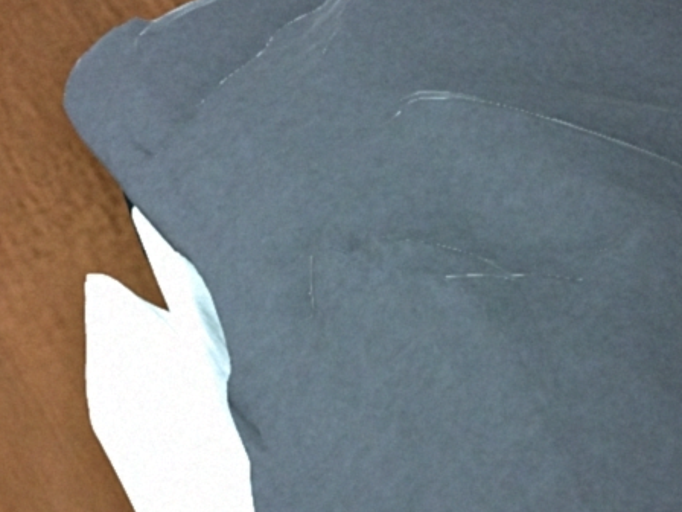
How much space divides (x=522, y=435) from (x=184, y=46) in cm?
14.2

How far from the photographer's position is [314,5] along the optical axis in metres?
0.678

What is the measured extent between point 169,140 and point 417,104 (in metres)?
0.052

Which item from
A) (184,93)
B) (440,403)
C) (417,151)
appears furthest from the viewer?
(184,93)

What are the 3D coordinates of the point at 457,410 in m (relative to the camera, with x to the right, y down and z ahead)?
(0.019, 0.025, 0.562)

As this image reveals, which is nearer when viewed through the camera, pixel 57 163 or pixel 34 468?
pixel 34 468

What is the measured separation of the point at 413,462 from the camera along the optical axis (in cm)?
56.3

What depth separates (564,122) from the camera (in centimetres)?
61.4

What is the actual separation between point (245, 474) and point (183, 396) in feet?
0.074

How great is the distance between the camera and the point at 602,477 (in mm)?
550

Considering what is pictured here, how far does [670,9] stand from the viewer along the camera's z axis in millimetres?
659

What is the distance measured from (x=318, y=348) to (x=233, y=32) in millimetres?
103

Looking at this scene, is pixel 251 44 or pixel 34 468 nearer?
pixel 34 468

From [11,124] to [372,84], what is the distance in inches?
3.16

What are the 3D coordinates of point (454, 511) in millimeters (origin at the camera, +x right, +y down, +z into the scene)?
(18, 41, 552)

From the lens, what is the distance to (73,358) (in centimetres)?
62.1

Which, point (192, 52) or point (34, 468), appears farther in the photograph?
point (192, 52)

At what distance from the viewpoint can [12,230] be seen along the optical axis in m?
0.648

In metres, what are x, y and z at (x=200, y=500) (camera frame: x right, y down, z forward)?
(-0.024, 0.041, 0.582)

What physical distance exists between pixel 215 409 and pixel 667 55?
11.9 centimetres

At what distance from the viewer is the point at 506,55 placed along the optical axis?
641mm

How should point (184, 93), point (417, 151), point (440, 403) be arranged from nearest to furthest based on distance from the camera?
1. point (440, 403)
2. point (417, 151)
3. point (184, 93)

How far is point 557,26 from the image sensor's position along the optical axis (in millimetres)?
650
